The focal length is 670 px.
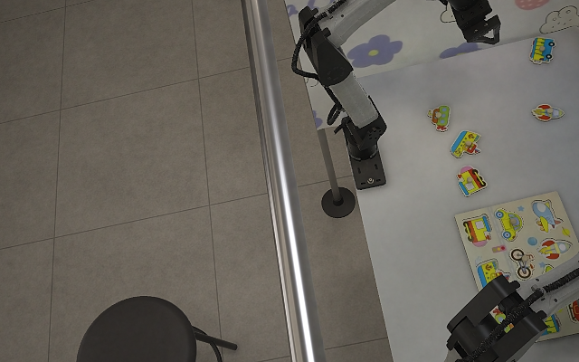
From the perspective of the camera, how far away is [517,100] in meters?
1.56

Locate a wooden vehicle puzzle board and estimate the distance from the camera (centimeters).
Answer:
(552, 248), 137.0 centimeters

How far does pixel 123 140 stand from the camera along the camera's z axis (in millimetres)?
2650

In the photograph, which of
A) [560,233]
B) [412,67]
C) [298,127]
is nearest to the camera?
[560,233]

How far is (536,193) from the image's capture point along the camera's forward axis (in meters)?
1.44

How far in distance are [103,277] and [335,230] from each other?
839 millimetres

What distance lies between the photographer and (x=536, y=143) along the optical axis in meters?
1.50

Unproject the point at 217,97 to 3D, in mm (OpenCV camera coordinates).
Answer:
(-289, -336, 2673)

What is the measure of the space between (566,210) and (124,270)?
1.53 meters

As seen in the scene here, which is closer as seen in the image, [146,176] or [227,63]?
[146,176]

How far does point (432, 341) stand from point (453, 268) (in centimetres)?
16.2

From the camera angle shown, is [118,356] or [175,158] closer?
[118,356]

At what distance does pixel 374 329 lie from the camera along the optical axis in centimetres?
210.4

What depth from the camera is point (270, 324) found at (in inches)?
85.56

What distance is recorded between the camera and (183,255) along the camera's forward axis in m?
2.35

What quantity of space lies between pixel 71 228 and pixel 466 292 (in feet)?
5.36

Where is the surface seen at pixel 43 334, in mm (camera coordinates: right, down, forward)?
(-848, 529, 2298)

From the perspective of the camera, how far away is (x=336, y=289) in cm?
219.2
